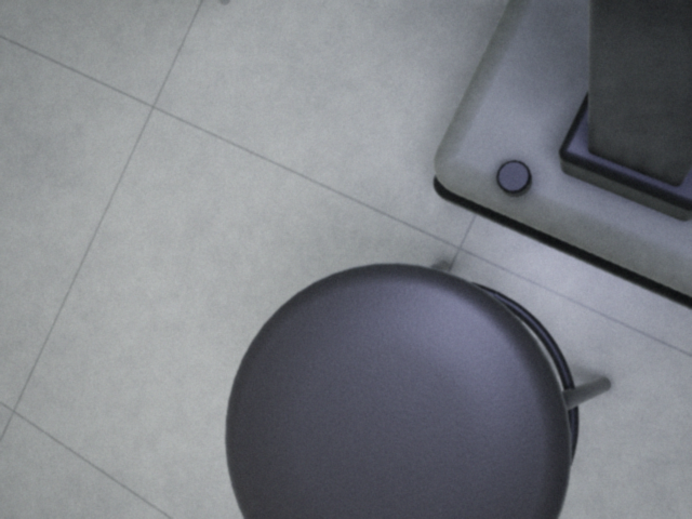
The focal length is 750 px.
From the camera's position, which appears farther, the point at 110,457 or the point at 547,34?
the point at 110,457

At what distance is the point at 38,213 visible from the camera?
1.375 m

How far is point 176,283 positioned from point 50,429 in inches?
13.84

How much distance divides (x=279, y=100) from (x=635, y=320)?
0.654 metres

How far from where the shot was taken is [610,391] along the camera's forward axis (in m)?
1.049

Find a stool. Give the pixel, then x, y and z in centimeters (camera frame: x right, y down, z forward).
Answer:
[444, 416], at (8.6, 13.7, 65.3)

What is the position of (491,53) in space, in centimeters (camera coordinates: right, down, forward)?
(18.4, -26.0, 94.8)

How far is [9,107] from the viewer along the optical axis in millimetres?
1419

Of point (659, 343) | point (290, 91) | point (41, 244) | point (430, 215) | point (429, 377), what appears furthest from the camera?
point (41, 244)

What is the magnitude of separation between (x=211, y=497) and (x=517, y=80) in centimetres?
79.8

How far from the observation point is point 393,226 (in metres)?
1.168

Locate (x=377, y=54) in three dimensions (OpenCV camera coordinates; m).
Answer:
(0.051, -0.329, 1.204)

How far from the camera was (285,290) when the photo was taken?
1212mm

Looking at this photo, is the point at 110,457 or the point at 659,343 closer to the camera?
the point at 659,343

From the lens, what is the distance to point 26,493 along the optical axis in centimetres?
132.3

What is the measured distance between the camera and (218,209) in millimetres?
1263

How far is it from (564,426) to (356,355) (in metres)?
0.190

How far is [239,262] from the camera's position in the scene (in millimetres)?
1242
